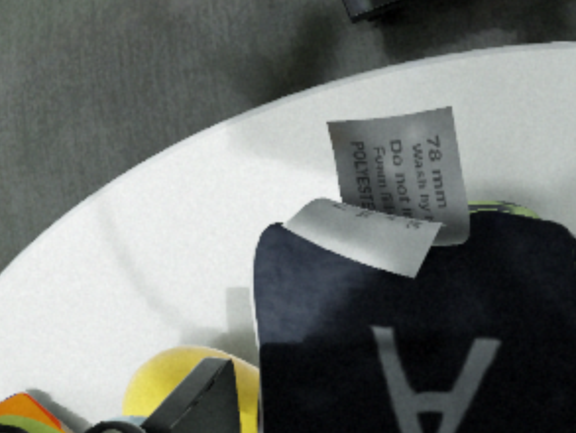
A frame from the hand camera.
Q1. Is the soft block at x=506, y=351 nearer than 5 centimeters to the camera or not? Return a boolean.
A1. False

Q2. What's the depth of the spot at x=417, y=374 in this frame? (in cm) Round it.
A2. ~11 centimeters.

Q3. I need the actual distance from the spot at x=52, y=339 to the spot at x=232, y=274, not the on-screen one. (in cm) Round it.
A3. ~9 centimeters.

Q4. how far is it the spot at x=317, y=335 to the soft block at x=506, y=351
(in cm) Round it.
A4. ~4 centimeters.

Q5. What's the distance between the spot at x=118, y=199 and the spot at x=417, y=374? (in cm) Round it.
A5. ~14 centimeters.

Q6. How far apart, point to point, are the spot at x=63, y=302 and the spot at x=179, y=156? (in cm) Round it.
A6. ~8 centimeters.

Q7. I'd like the distance from the camera to the spot at x=118, y=199. (in cm) Round it.
A7. ~20 centimeters.

